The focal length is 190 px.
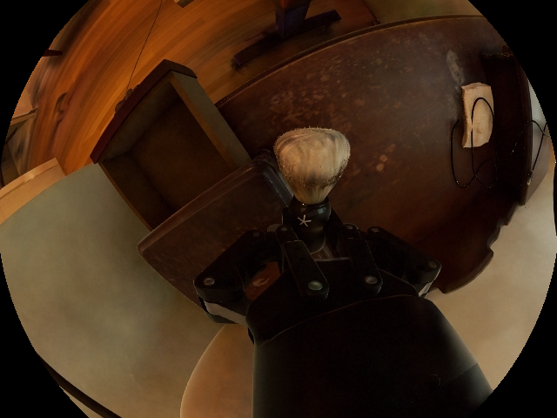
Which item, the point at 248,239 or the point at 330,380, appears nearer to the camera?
the point at 330,380

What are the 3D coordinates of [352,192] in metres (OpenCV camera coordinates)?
(0.130, -0.028, 0.322)

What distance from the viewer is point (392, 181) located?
0.311 m

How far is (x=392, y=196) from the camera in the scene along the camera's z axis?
0.326 metres

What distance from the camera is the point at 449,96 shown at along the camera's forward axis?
0.726 ft

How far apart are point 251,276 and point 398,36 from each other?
1.286 ft

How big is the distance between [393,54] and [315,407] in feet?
1.246

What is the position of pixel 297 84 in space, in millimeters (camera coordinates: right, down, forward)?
(27, -177, 237)

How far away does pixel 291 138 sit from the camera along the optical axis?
11.5 cm

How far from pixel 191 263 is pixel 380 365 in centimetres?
25.3

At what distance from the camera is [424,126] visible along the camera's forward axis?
0.258 m

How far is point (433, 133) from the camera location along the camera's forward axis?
0.262 metres

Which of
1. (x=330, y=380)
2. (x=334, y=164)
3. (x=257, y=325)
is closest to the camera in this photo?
(x=330, y=380)

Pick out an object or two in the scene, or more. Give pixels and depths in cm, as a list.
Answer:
- folded cloth (482, 136): 23.3 cm

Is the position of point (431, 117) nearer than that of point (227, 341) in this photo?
No

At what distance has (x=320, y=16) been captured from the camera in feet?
2.027

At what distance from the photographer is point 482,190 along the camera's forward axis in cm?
31.6

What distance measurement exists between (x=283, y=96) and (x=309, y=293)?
0.262 metres
